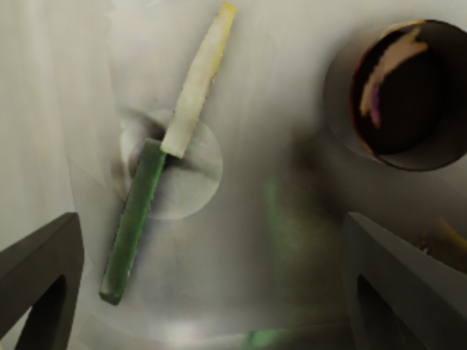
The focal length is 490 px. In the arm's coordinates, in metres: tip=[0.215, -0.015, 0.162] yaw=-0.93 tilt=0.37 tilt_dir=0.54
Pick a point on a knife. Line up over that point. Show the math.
Knife: pixel (214, 48)
Spot straight below the gripper: (202, 139)
Offset right in the picture ≈ 0.006 m
Offset up in the picture ≈ 0.052 m
Picture right, in the arm's axes = (cos(yaw), sin(yaw)) = (cos(-0.93), sin(-0.93)) = (0.598, -0.802)
Picture up, in the arm's axes = (-sin(yaw), cos(yaw)) = (0.802, 0.598)
Move = offset right × picture right + offset up × picture up = 0.006 × (0.598, -0.802) + 0.052 × (0.802, 0.598) = (0.045, 0.026) m
New position = tip + move = (0.215, -0.015) + (0.045, 0.026) = (0.260, 0.011) m
Length of the move = √(0.045² + 0.026²) = 0.052 m
Already lined up (within 0.02 m)? 0.052 ≥ 0.02, so no
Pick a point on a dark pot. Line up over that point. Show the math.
Dark pot: pixel (401, 80)
Spot straight below the gripper: (202, 139)
Offset right in the picture ≈ 0.117 m
Offset up in the picture ≈ 0.034 m
Picture right, in the arm's axes = (cos(yaw), sin(yaw)) = (cos(-0.93), sin(-0.93)) = (0.598, -0.802)
Picture up, in the arm's axes = (-sin(yaw), cos(yaw)) = (0.802, 0.598)
Move = offset right × picture right + offset up × picture up = 0.117 × (0.598, -0.802) + 0.034 × (0.802, 0.598) = (0.097, -0.074) m
New position = tip + move = (0.215, -0.015) + (0.097, -0.074) = (0.312, -0.089) m
Length of the move = √(0.097² + (-0.074)²) = 0.122 m
Already lined up (within 0.02 m)? 0.122 ≥ 0.02, so no
